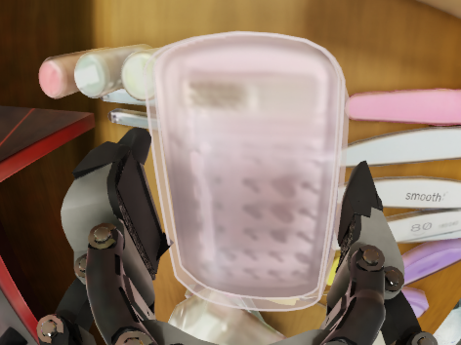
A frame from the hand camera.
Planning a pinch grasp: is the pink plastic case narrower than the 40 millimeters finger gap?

No.

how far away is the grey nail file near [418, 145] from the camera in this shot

226 millimeters.

